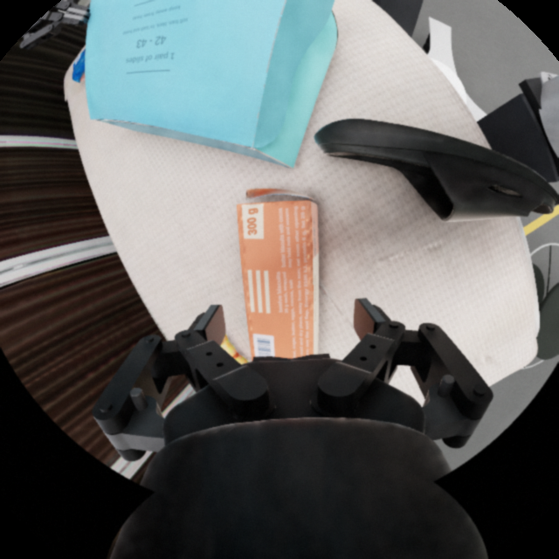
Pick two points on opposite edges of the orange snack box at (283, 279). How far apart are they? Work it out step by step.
Actual size ≈ 8.9 cm
Opposite edges: (243, 282), (318, 277)
Size in the image = √((318 − 243)² + (282 − 277)²) = 75 px
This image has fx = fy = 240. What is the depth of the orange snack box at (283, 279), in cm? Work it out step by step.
Distance from the camera = focal length × actual size ÷ size in the image = 240 × 8.9 ÷ 75 = 28.5 cm
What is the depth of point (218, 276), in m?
0.345
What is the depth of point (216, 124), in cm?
17.9
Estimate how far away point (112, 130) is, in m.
0.329
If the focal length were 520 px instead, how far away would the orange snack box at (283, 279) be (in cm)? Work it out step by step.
Distance from the camera = focal length × actual size ÷ size in the image = 520 × 8.9 ÷ 75 = 61.7 cm
